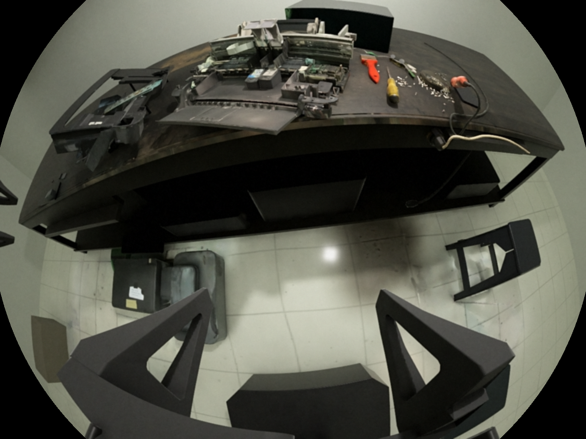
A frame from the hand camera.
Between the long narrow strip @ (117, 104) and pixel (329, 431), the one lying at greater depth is pixel (329, 431).
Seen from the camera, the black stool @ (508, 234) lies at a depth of 19.9 inches.
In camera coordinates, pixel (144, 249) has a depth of 36.7 inches.
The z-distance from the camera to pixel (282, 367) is 31.3 inches.
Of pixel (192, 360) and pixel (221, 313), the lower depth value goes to pixel (192, 360).
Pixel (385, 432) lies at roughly 16.9 inches from the camera.
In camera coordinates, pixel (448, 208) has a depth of 34.9 inches.
